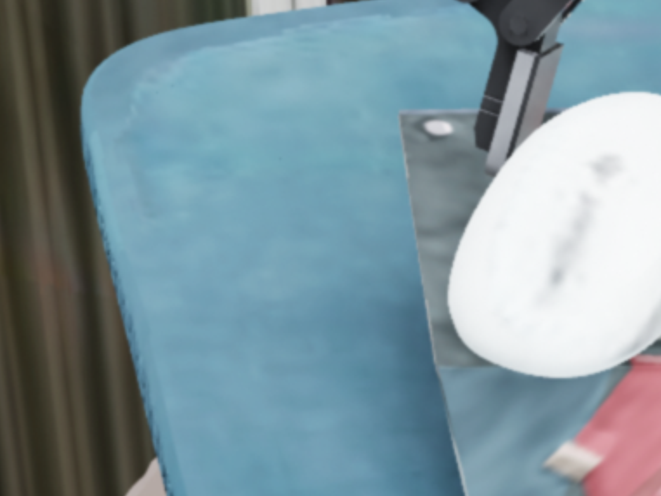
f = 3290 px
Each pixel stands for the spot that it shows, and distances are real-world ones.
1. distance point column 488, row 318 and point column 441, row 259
Roughly 2.5 inches.
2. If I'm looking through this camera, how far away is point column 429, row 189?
Roughly 37.0 inches.
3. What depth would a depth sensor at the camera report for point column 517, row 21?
Roughly 34.9 inches.
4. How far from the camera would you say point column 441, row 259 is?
Roughly 36.1 inches.
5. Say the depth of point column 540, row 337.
Roughly 33.5 inches.
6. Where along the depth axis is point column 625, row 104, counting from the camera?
Roughly 35.2 inches.
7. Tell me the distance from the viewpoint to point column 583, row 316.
Roughly 33.4 inches.
